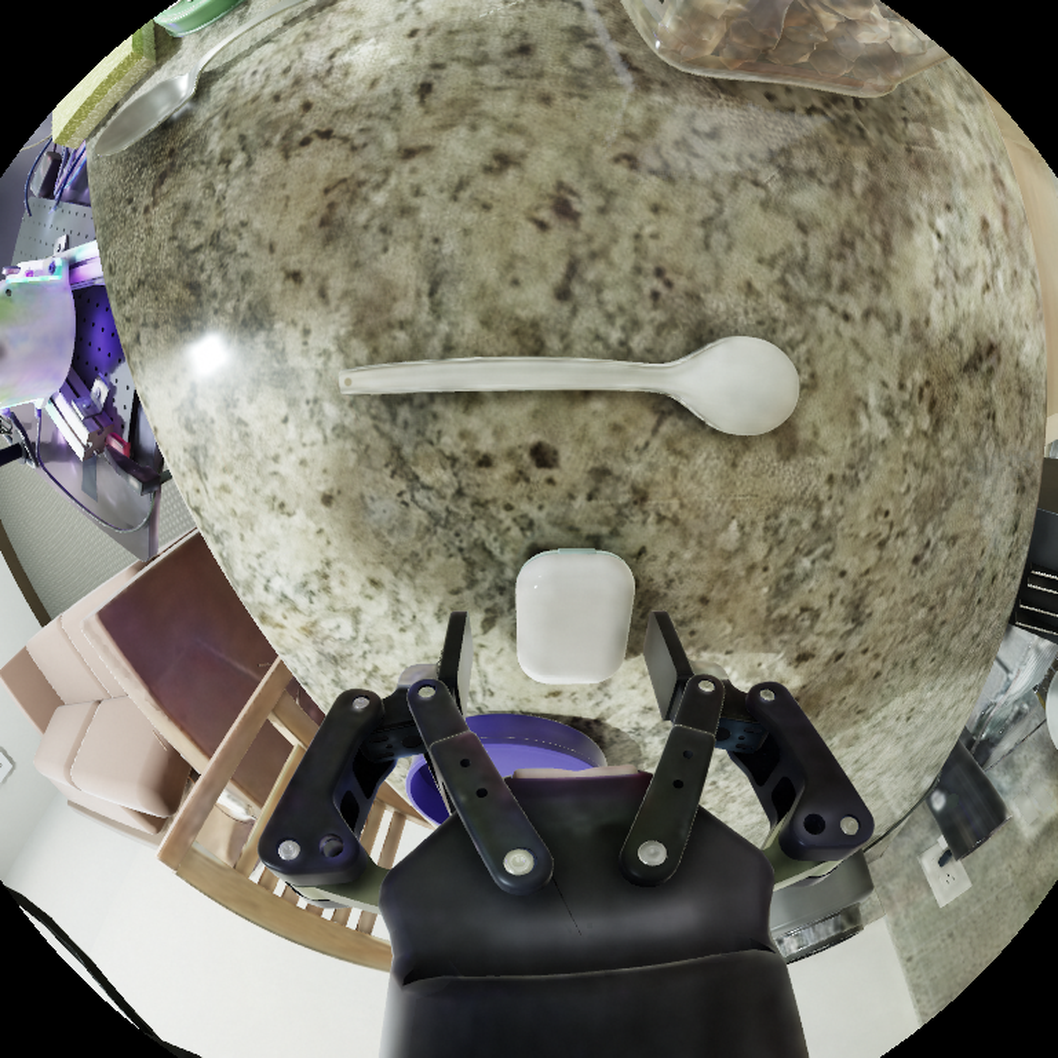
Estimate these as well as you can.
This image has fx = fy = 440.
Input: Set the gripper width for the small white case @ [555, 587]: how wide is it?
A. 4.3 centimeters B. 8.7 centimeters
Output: A.
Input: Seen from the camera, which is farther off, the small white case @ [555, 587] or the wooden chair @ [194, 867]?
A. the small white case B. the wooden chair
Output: B.
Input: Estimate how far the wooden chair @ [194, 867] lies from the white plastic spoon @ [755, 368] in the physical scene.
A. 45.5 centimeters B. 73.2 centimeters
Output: B.
